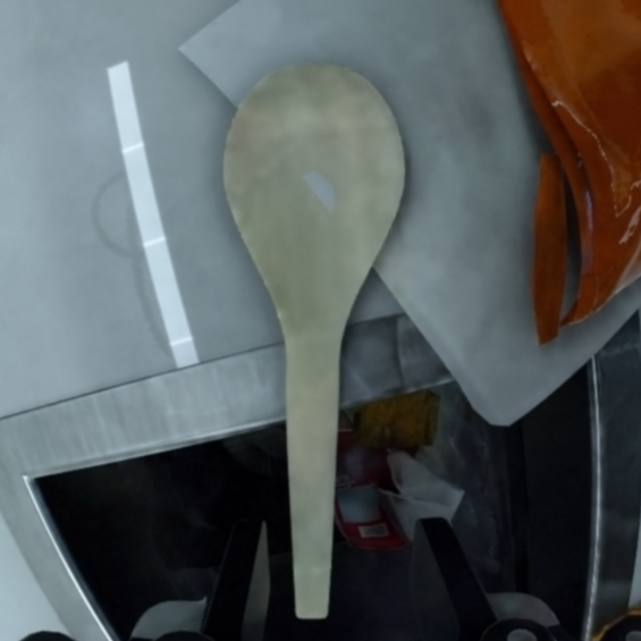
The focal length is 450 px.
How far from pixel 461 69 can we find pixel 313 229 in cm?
5.3

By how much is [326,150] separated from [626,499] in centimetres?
12.6

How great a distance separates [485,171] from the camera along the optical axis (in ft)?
0.308

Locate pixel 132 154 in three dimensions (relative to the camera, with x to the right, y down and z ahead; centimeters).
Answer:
(-4.3, -3.9, 9.4)

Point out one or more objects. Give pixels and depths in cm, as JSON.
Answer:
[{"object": "beige spoon", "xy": [266, 157], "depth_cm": 9.1}]

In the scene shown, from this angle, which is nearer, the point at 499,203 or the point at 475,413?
the point at 499,203

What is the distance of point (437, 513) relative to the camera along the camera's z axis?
30.9 centimetres

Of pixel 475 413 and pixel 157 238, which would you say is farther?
pixel 475 413

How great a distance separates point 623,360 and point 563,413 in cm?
2.7

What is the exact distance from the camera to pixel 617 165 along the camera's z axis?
70mm

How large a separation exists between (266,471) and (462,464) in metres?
0.176

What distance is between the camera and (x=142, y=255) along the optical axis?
9.6cm

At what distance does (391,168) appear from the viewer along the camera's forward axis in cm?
8.9

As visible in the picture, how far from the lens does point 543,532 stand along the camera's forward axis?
145 millimetres

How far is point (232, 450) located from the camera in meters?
0.404

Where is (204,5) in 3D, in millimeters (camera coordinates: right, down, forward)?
(-28, -79, 91)

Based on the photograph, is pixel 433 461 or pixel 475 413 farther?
pixel 433 461

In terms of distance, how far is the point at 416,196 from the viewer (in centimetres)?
9.4
